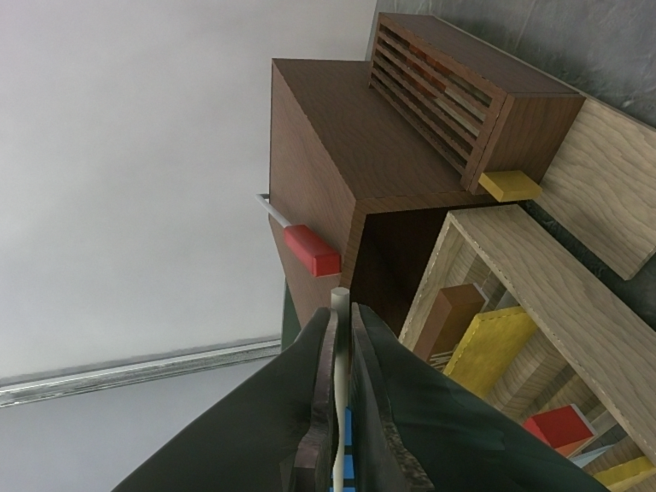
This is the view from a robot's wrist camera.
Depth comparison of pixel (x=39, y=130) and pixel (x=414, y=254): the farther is pixel (x=39, y=130).
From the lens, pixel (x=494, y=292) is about 21.7 cm away.
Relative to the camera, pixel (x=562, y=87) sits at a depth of 19.8 cm.
